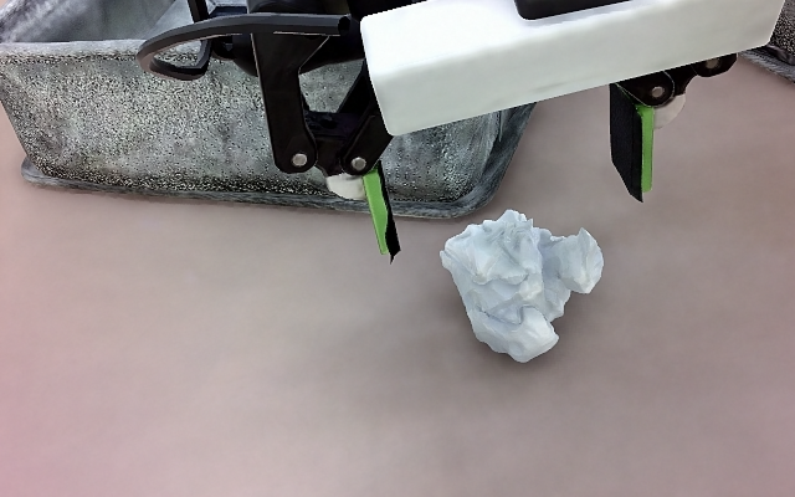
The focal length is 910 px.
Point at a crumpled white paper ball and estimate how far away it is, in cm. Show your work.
Position in the image: (511, 257)
Edge pixels: (465, 308), (598, 246)
Apparent span = √((598 - 465)² + (308 - 246)²) = 147 px
True span ≈ 5.5 cm
Distance = focal length × true span / apparent span = 910 × 5.5 / 147 = 34.0 cm
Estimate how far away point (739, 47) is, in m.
0.175
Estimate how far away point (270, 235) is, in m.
0.442
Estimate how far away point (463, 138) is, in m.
0.405
